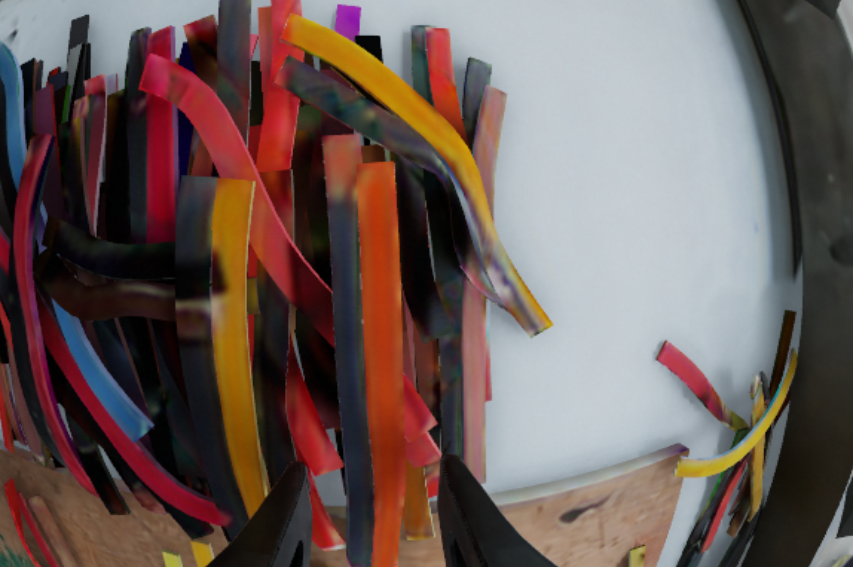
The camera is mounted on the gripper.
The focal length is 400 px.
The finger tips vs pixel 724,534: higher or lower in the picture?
higher
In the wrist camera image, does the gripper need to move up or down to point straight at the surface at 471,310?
up
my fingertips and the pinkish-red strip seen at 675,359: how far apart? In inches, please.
5.2
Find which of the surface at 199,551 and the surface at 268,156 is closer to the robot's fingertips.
surface at 268,156
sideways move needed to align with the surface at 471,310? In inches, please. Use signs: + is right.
1.3
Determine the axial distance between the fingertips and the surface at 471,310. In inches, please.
1.8
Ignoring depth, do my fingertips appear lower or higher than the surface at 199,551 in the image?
higher
